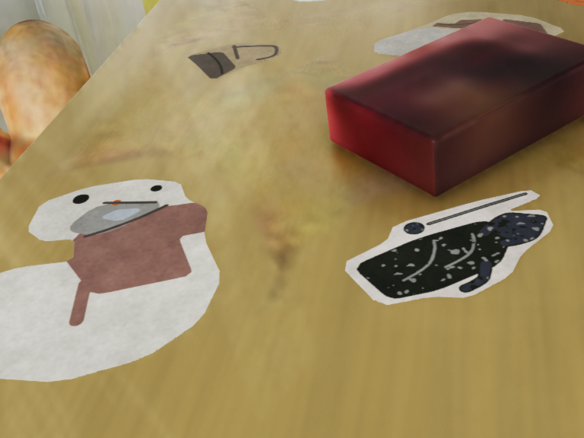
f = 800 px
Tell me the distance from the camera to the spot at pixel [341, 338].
24.5cm
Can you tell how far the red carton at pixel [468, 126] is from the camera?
29.3cm
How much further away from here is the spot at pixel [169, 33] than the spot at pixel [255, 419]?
25.7cm
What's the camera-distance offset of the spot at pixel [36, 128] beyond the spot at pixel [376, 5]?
66.1cm
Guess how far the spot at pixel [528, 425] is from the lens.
20.9cm
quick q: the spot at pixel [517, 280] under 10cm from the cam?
no
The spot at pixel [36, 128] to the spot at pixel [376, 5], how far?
77.9cm
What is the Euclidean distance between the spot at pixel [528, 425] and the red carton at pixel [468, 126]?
12.2cm
